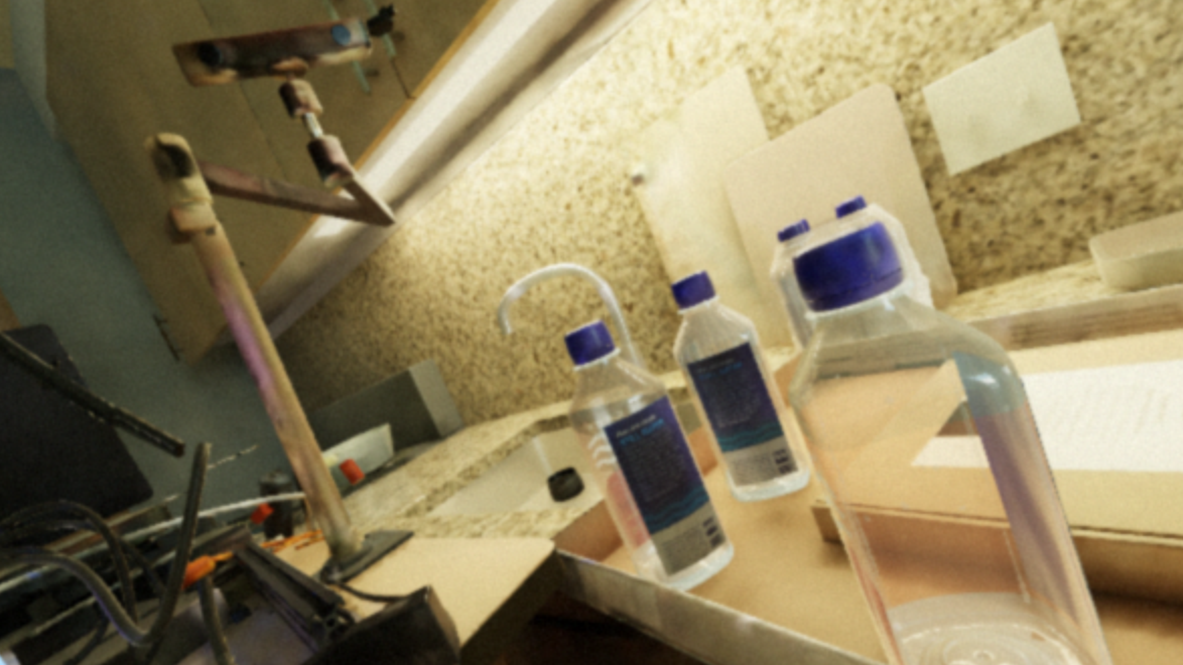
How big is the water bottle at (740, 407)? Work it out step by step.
True span: about 15.4 cm
Endpoints: (699, 304), (776, 495)
Apparent span = sqrt((776 - 699)^2 + (495 - 304)^2) = 206 px
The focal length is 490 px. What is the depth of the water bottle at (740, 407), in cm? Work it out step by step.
Distance from the camera = focal length * true span / apparent span = 490 * 15.4 / 206 = 36.6 cm
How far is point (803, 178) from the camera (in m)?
0.691
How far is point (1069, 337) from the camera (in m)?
0.386
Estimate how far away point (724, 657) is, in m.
0.241
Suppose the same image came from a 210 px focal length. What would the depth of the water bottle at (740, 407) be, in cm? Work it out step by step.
Distance from the camera = focal length * true span / apparent span = 210 * 15.4 / 206 = 15.7 cm
